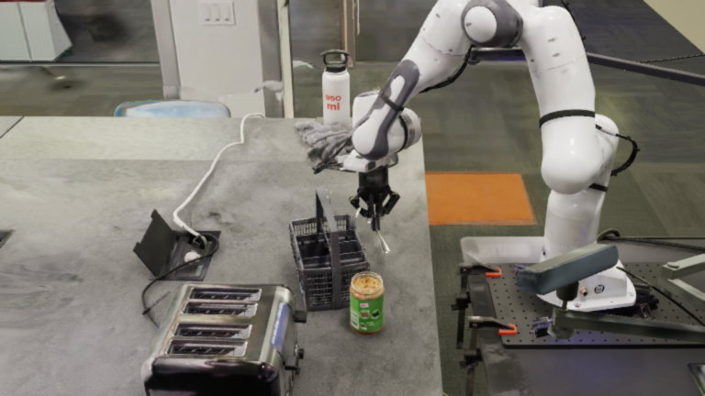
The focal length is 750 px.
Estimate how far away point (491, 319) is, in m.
1.600
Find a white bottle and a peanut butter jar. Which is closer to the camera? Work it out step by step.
White bottle: at (333, 86), depth ≈ 248.6 cm
Peanut butter jar: at (368, 297), depth ≈ 158.2 cm
Depths: 158.2 < 248.6
Closer: peanut butter jar
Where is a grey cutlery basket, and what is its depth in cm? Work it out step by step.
Location: (340, 258)
Endpoints: (315, 198), (343, 308)
Size in pixels = sqrt((343 - 315)^2 + (308 - 198)^2) = 114 px
Real size ≈ 27.6 cm
Distance = focal length * real size / size in pixels = 750 * 27.6 / 114 = 181.6 cm
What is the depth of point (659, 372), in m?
1.513
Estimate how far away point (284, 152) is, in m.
2.460
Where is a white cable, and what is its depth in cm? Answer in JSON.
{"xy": [176, 221], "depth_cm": 200.8}
